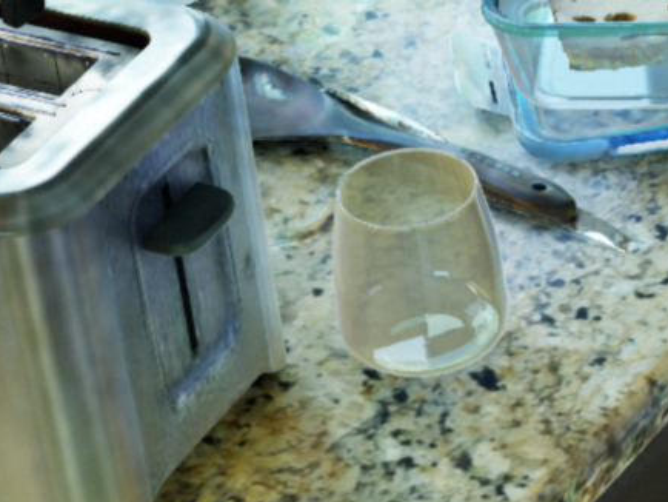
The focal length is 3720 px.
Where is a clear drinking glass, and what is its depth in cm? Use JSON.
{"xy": [450, 270], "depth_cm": 173.7}
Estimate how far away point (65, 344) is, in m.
1.616
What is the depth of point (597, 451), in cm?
173.1
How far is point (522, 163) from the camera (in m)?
1.918
